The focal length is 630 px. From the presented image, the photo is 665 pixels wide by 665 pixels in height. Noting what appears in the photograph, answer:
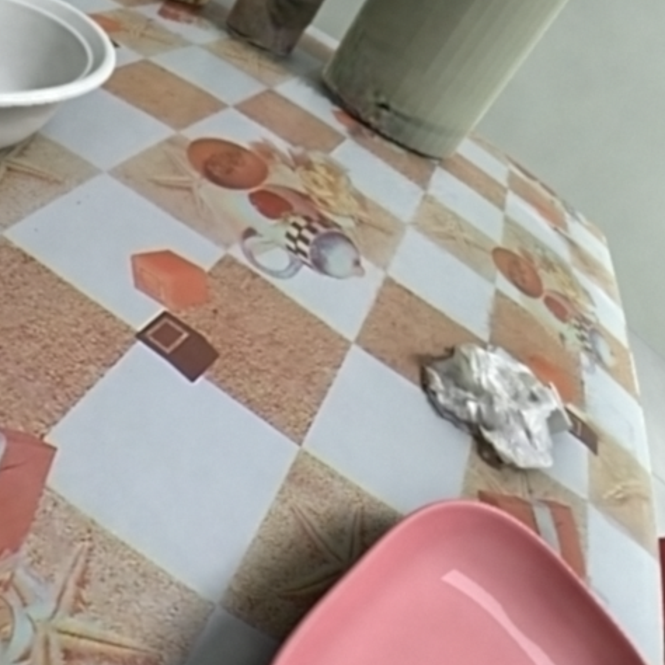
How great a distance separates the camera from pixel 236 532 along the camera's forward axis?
0.569 feet

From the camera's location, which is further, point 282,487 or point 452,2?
point 452,2

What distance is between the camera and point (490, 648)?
184mm

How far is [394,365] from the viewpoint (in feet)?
0.885

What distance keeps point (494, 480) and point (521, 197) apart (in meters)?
0.369

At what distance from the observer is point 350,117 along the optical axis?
460 millimetres

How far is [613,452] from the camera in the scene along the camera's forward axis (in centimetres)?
32.5

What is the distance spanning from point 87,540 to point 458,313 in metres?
0.233

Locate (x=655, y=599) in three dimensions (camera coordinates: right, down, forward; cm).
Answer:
(15.9, 12.4, 25.8)

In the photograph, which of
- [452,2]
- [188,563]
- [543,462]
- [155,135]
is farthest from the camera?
[452,2]

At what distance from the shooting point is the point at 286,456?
20.4 cm

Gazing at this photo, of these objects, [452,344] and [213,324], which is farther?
[452,344]

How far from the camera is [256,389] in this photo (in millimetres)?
217

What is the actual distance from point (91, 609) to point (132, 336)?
0.095 meters

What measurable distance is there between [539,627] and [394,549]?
6.9cm

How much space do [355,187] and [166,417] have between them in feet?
0.744

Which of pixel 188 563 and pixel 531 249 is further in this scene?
pixel 531 249

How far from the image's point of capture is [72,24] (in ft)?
0.831

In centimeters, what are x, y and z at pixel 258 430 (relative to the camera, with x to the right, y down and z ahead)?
(-2.4, 3.2, 20.5)

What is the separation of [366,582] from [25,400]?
110mm

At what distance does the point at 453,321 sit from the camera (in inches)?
12.63

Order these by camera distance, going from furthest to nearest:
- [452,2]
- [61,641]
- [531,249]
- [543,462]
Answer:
[531,249]
[452,2]
[543,462]
[61,641]

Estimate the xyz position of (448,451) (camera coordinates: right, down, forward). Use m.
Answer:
(0.047, 0.047, 0.247)
